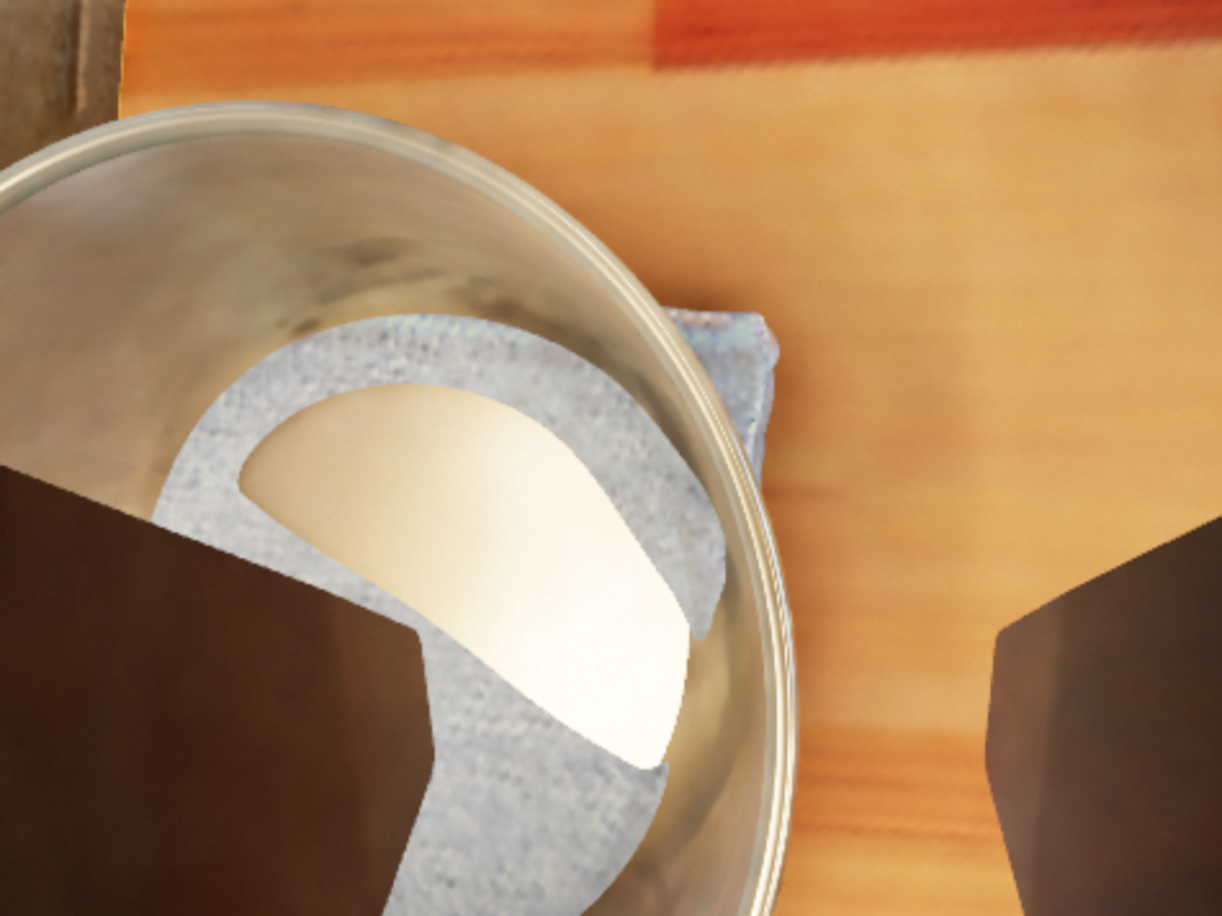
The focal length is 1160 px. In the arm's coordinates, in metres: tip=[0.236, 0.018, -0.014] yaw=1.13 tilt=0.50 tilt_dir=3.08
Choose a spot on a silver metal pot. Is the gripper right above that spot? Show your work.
Silver metal pot: at (371, 219)
Where the gripper would land: (763, 642)
Error right in the image ≈ -0.054 m
Error up in the image ≈ 0.044 m
Image right, in the arm's axes = (cos(yaw), sin(yaw)) = (cos(1.13), sin(1.13)) = (0.427, 0.904)
Image up, in the arm's axes = (-sin(yaw), cos(yaw)) = (-0.904, 0.427)
Move = error right × image right + error up × image up = -0.054 × (0.427, 0.904) + 0.044 × (-0.904, 0.427) = (-0.063, -0.030) m
Target = tip + move = (0.236, 0.018) + (-0.063, -0.030) = (0.173, -0.012) m
Length of the move = √((-0.063)² + (-0.030)²) = 0.070 m
Lined up (within 0.02 m)? 0.070 ≥ 0.02, so no
